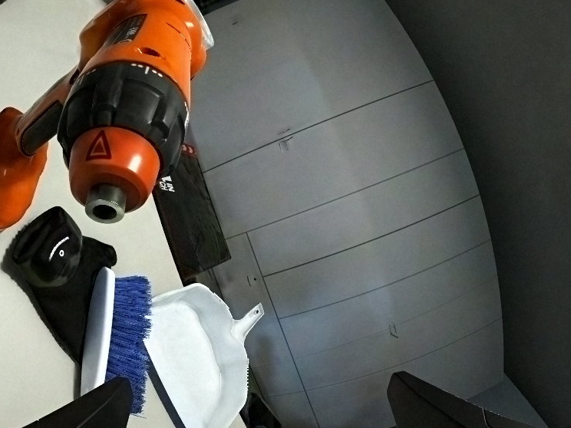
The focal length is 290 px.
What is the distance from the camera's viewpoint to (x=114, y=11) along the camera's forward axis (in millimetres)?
106

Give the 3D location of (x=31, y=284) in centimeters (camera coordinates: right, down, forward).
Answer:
(-22.9, 7.0, 18.3)

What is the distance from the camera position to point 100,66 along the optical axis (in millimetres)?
73

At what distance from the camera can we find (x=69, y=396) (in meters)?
0.187

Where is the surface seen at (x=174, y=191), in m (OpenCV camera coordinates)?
(-0.528, -0.106, 1.295)

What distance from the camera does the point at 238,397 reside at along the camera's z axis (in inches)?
17.45

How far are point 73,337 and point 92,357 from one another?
0.032 m

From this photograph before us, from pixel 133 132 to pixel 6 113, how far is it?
0.696ft

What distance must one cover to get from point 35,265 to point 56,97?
0.152 meters

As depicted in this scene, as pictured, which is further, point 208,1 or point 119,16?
point 208,1

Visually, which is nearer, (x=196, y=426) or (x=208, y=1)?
(x=196, y=426)

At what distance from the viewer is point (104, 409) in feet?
0.176

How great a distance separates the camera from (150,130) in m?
0.077

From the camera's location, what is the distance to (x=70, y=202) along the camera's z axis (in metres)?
0.283

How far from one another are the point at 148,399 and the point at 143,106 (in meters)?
0.376

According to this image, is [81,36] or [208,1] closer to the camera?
[81,36]

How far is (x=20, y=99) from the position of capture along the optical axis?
220 millimetres

